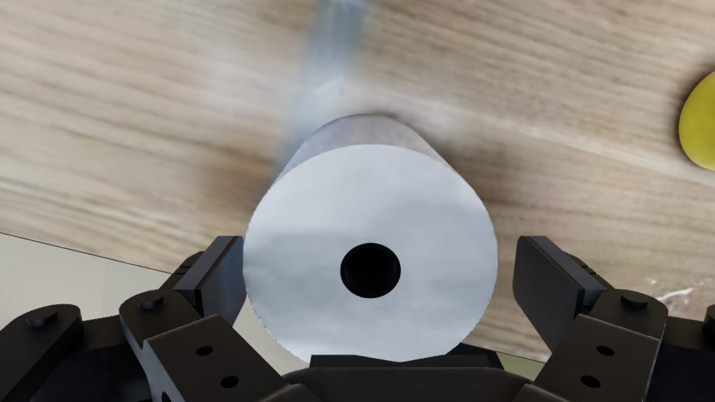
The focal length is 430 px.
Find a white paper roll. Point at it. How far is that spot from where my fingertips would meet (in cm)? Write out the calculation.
Where the fingertips would meet: pixel (379, 256), depth ~ 14.1 cm
White paper roll: pixel (313, 246), depth ~ 11.4 cm
Ahead = object depth - fingertip depth = 11.4 - 14.1 = -2.7 cm
Right of the fingertips ~ -1.9 cm
Down from the fingertips ~ -0.6 cm
Straight-line distance = sqrt(ahead**2 + right**2 + down**2) = sqrt((-2.7)**2 + (-1.9)**2 + (-0.6)**2) = 3.4 cm
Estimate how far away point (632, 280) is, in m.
0.207
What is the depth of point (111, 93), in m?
0.180
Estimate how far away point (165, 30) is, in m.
0.173
